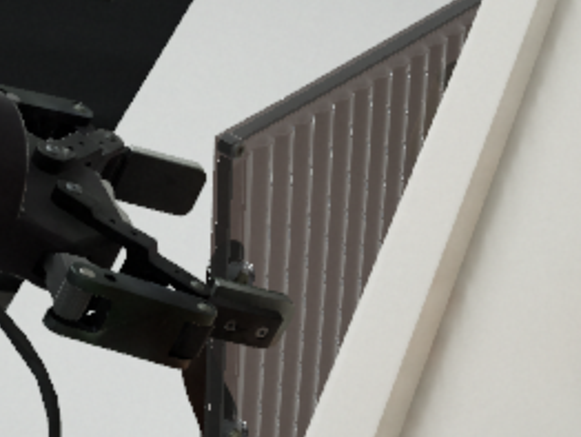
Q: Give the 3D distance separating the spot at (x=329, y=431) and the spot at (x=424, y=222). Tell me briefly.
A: Somewhere around 117 mm.
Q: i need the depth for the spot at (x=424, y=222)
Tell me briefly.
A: Depth: 989 mm.
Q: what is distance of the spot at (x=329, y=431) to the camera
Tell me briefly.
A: Estimated at 894 mm.
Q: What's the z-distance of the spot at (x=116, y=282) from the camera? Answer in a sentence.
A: The depth is 1079 mm.
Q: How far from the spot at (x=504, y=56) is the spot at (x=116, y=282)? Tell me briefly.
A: roughly 158 mm
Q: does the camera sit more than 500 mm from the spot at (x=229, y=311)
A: yes
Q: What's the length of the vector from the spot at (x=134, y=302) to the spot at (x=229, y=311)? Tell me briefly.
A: Just about 50 mm.
